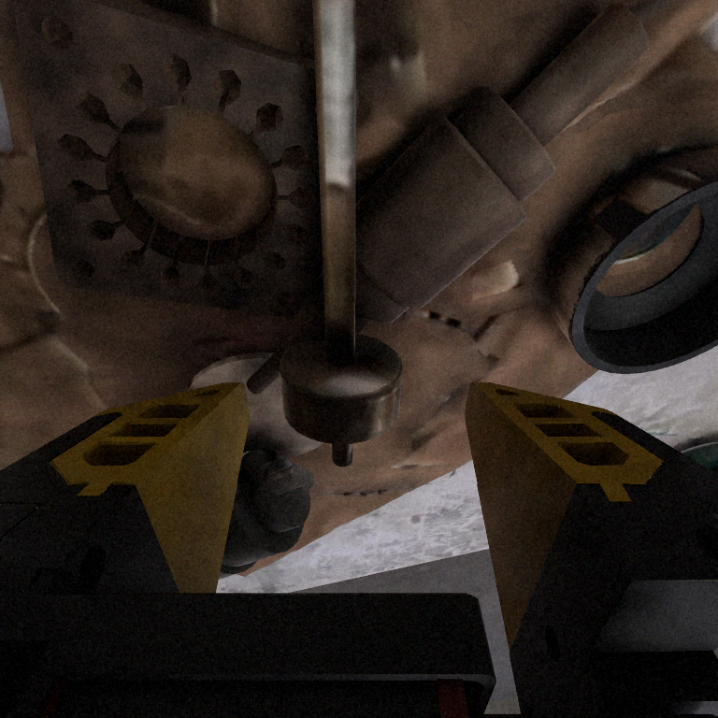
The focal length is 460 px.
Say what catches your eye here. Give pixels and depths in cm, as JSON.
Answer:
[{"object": "armature", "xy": [413, 250], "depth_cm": 11.8}, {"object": "brown square metal stator", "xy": [97, 82], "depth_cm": 9.8}, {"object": "dark grey ring", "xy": [599, 337], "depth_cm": 18.1}]

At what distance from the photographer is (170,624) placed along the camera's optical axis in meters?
0.051

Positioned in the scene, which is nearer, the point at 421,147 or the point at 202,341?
the point at 421,147

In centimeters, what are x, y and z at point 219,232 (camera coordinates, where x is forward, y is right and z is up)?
(14.0, -4.2, 3.8)

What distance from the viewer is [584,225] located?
145 mm

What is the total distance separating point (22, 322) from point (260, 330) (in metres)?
0.077

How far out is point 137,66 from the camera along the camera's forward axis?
0.097 m

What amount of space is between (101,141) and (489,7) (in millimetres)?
95

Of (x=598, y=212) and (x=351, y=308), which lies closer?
(x=351, y=308)

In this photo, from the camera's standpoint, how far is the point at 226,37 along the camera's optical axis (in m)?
0.100

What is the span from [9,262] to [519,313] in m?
0.172

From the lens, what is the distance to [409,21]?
10.7 centimetres

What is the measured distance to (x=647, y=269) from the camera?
173 millimetres

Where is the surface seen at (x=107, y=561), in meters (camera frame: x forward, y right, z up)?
(0.067, -0.036, -0.029)

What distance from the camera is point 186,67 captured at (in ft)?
0.361

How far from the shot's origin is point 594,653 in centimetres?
7.1

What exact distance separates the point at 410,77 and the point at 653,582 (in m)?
0.115
